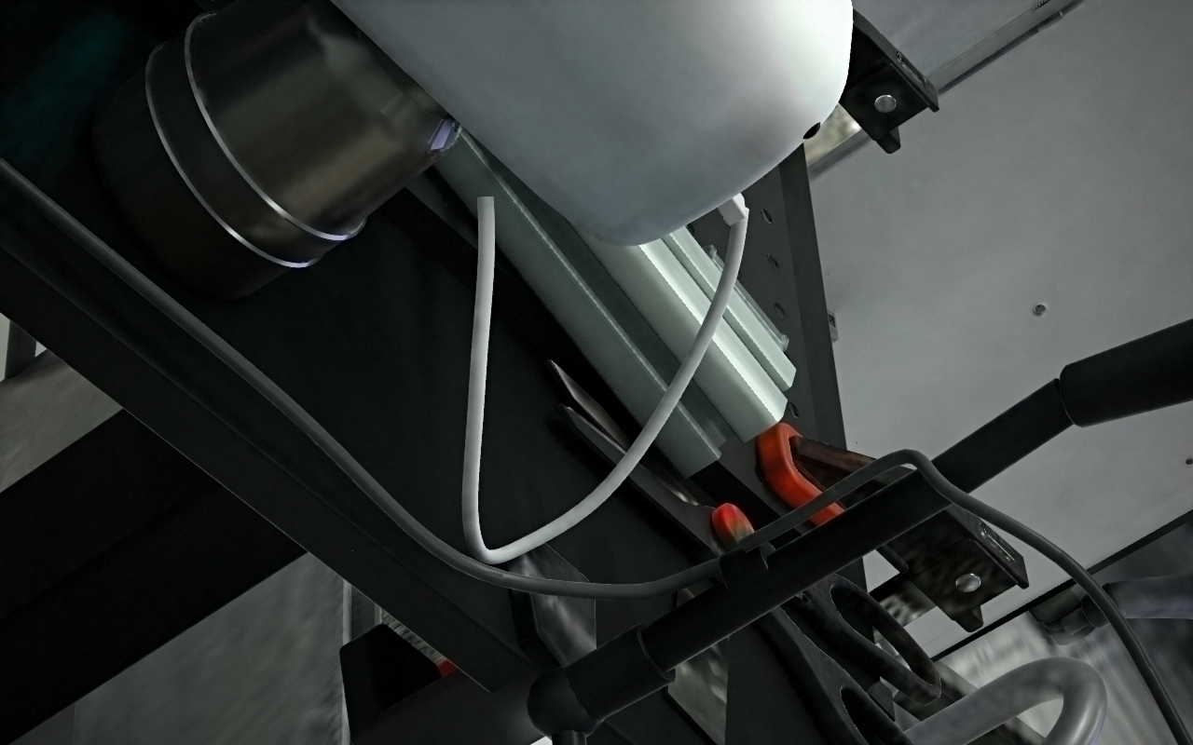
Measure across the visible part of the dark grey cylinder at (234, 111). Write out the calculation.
Physical size ≈ 6.9 cm
Edge pixels: (170, 40), (349, 238)
Size in pixels = √((349 − 170)² + (238 − 40)²) = 267 px
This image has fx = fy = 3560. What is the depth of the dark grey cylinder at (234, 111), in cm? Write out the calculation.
Distance from the camera = focal length × physical size / size in pixels = 3560 × 6.9 / 267 = 92.0 cm
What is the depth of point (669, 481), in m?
1.09
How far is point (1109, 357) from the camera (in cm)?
89.6
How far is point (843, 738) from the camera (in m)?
1.10
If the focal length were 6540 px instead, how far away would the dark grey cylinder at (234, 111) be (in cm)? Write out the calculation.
Distance from the camera = focal length × physical size / size in pixels = 6540 × 6.9 / 267 = 169.0 cm
